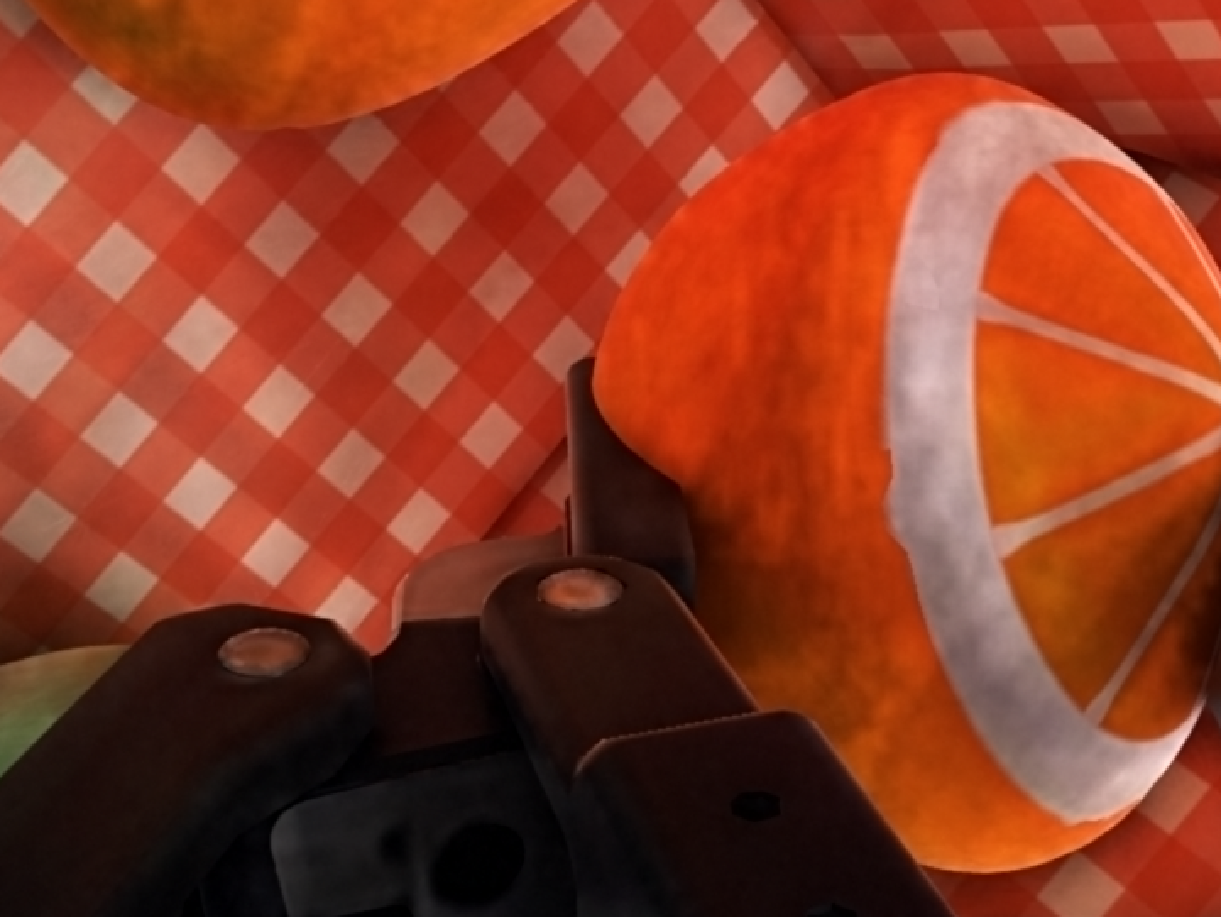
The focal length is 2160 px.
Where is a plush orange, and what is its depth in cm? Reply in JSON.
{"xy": [1013, 604], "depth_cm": 13.9}
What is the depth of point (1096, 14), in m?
0.180
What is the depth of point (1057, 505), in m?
0.139
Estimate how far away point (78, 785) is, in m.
0.109
